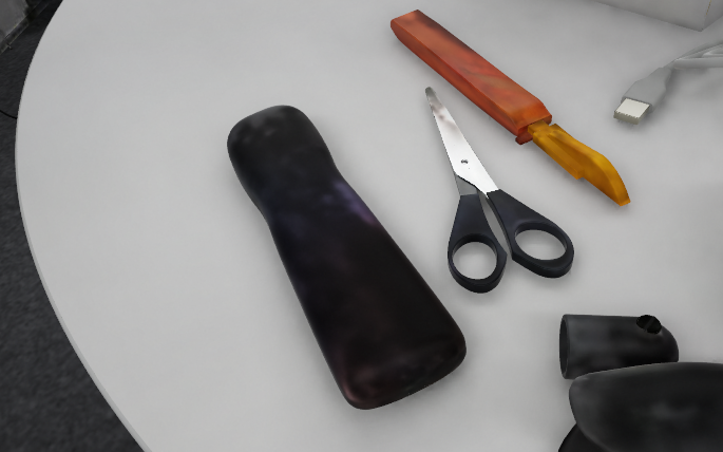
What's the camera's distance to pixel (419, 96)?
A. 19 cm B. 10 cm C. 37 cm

C. 37 cm

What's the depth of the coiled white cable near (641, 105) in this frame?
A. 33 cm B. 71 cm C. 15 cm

A. 33 cm

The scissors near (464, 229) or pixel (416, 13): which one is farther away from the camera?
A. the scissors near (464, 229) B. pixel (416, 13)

B. pixel (416, 13)

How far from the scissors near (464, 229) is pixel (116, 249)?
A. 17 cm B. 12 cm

A. 17 cm

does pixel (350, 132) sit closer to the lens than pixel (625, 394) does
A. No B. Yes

A. No

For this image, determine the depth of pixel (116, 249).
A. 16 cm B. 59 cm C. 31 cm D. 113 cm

C. 31 cm

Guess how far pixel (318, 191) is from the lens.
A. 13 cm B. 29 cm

B. 29 cm

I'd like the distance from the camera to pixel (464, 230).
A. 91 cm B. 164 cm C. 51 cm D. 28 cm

D. 28 cm

